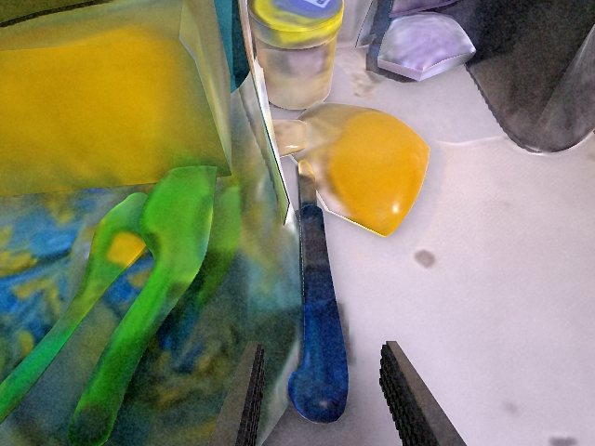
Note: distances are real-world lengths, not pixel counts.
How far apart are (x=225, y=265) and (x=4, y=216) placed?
0.179 m

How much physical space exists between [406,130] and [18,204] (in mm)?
319

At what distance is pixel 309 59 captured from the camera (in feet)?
0.829

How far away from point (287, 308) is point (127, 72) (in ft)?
0.550

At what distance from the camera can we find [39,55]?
0.507 ft

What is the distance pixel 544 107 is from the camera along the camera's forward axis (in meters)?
0.254

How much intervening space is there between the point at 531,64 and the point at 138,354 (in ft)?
1.206

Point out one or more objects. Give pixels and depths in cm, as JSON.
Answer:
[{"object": "green spatula", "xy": [170, 242], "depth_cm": 20.8}, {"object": "purple packet", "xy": [410, 49], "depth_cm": 27.8}, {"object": "green spoon", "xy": [123, 243], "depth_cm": 22.2}, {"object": "jar", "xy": [291, 76], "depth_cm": 26.6}]

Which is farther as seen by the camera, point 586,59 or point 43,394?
point 586,59

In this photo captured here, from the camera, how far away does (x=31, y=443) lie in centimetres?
17.4

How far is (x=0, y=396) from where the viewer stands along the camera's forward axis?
162 mm

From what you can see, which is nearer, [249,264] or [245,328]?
[245,328]

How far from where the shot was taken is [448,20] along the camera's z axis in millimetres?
296

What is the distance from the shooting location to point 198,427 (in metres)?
0.175

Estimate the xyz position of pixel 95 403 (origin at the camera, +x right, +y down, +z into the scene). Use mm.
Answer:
(-107, 96, 165)

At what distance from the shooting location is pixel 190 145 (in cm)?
21.6

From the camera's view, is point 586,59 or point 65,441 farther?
point 586,59

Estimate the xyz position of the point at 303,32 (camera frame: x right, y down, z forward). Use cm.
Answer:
(0.4, -14.1, 23.0)
